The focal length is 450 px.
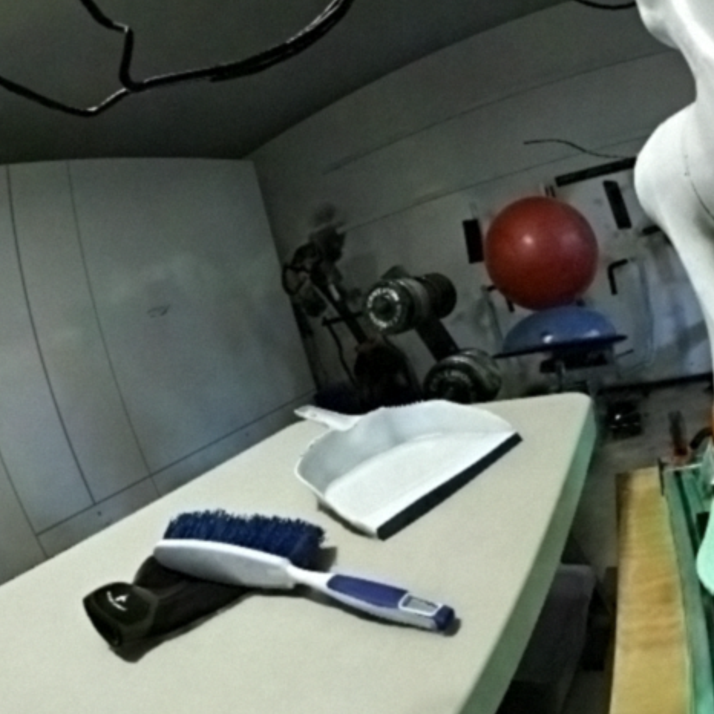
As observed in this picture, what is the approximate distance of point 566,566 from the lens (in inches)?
40.17

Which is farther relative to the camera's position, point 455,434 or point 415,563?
point 455,434

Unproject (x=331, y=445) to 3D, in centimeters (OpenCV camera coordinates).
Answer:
(-3.4, 11.6, 58.4)

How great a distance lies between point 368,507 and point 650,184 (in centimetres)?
41.0

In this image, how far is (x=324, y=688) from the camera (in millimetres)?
227

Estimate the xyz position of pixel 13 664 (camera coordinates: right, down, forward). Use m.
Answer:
(-0.334, 0.292, 0.267)

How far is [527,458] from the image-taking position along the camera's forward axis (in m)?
0.463

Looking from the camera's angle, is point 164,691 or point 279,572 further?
point 279,572

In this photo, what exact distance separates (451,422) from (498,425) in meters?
0.076

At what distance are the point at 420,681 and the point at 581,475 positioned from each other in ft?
1.076

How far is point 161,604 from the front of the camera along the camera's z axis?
1.073 feet

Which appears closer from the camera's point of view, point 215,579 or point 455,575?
point 455,575

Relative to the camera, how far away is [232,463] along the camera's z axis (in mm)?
775

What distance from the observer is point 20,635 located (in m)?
0.317

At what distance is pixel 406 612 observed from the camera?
0.265 metres

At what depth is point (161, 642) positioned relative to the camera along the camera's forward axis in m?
0.300

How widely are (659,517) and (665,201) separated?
39.7 centimetres
